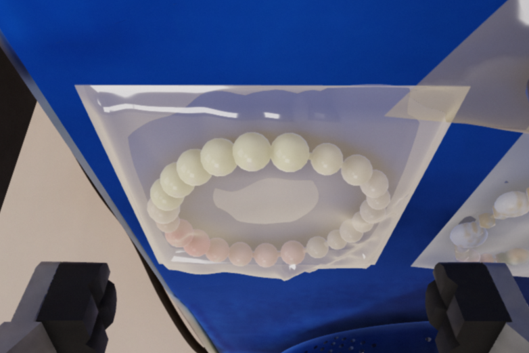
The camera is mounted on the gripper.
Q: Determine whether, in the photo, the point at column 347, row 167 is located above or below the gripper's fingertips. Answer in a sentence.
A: The point at column 347, row 167 appears above the gripper's fingertips in the photo.
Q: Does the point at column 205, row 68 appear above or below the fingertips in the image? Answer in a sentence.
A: The point at column 205, row 68 appears above the fingertips in the image.
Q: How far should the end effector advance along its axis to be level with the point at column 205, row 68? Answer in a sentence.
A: Along where the gripper points, the separation between its tips and the point at column 205, row 68 is 0.3 inches.
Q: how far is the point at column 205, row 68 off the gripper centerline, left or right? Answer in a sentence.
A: I need to move sideways to line up with the point at column 205, row 68, and the move is 0.5 inches to the left.
